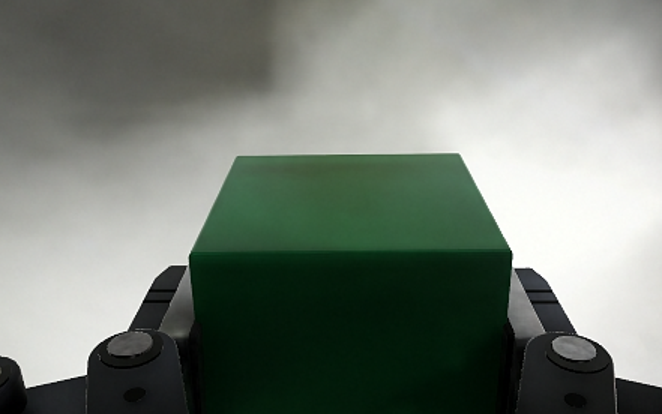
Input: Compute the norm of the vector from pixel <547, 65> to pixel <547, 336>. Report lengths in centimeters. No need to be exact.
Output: Just about 16 cm.
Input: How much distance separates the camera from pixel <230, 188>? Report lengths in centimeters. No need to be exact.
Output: Around 13 cm.
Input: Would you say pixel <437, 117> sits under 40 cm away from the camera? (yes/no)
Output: yes
